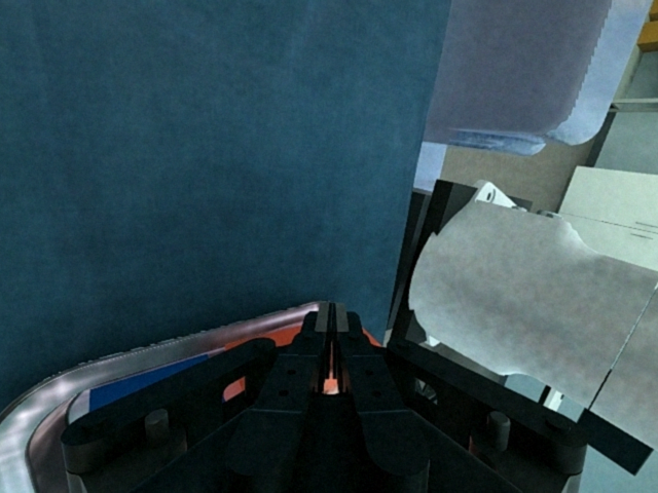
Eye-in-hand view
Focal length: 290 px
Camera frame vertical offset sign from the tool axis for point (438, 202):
up
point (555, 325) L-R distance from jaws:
151 millimetres right
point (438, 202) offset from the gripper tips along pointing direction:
114 millimetres
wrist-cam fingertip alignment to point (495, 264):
128 millimetres right, then 14 millimetres up
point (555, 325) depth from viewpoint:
193 millimetres
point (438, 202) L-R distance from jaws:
94 millimetres right
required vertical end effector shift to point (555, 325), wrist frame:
19 millimetres down
